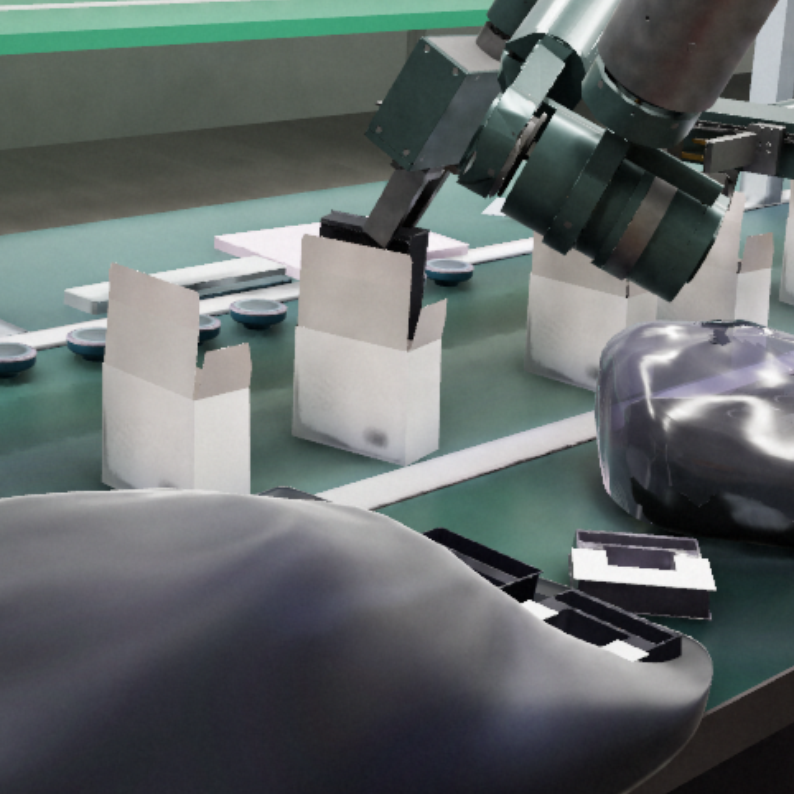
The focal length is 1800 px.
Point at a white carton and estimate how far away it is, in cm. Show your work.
Pixel: (361, 317)
Edges: (362, 454), (375, 247)
Size in pixels = sqrt((375 - 362)**2 + (454 - 247)**2) = 207 px
Real size ~ 16.2 cm
Depth = focal length * real size / size in pixels = 1800 * 16.2 / 207 = 140.9 cm
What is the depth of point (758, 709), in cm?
104.2
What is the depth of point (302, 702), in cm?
77.6
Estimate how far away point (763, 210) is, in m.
2.344
